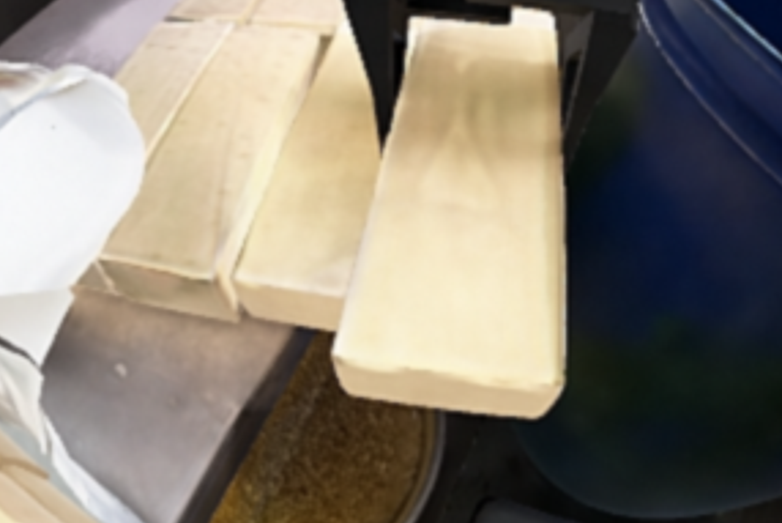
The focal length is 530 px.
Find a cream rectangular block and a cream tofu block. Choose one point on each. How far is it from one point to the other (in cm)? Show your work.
Cream rectangular block: pixel (452, 247), depth ~ 19.3 cm
Cream tofu block: pixel (159, 69), depth ~ 34.5 cm
Offset in the image plane ~ 24.1 cm
Depth offset = 34.5 - 19.3 = 15.2 cm
Straight-line distance = sqrt(offset in the image plane**2 + depth offset**2) = sqrt(24.1**2 + 15.2**2) = 28.5 cm
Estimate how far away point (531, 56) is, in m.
0.27
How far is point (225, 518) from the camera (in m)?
0.63
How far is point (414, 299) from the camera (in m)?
0.18
